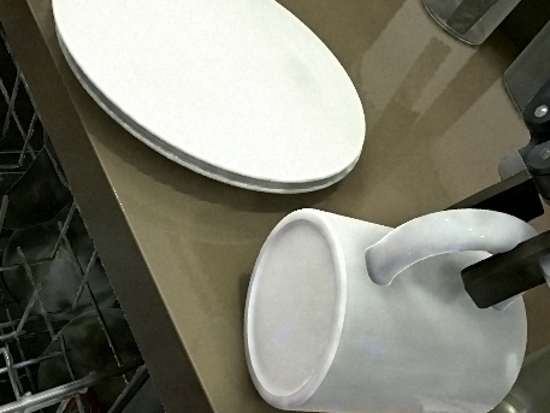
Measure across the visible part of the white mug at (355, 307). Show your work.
Real span ≈ 12.3 cm
Edge pixels: (245, 302), (525, 317)
Span in the image = √((525 - 245)² + (317 - 302)²) = 280 px
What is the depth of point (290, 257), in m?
0.259
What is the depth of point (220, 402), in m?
0.254
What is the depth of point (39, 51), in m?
0.346
